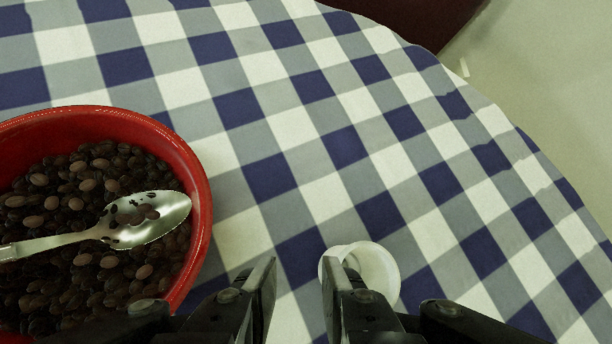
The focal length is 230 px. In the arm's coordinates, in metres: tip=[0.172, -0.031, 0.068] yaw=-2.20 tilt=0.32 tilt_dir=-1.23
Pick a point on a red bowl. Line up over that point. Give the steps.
Red bowl: pixel (32, 133)
Going straight down, the gripper lands at: (281, 262)
Error right in the picture: about -0.172 m
Error up in the picture: about 0.085 m
Picture right, in the arm's axes = (cos(yaw), sin(yaw)) = (cos(-2.20), sin(-2.20)) = (-0.589, -0.808)
Picture up, in the arm's axes = (-sin(yaw), cos(yaw)) = (0.808, -0.589)
Move = error right * picture right + error up * picture up = -0.172 * (-0.589, -0.808) + 0.085 * (0.808, -0.589) = (0.170, 0.089) m
New position = tip + move = (0.172, -0.031) + (0.170, 0.089) = (0.342, 0.058) m
Length of the move = sqrt(0.170^2 + 0.089^2) = 0.192 m
Lined up before moving (within 0.02 m)? 0.192 >= 0.02, so no
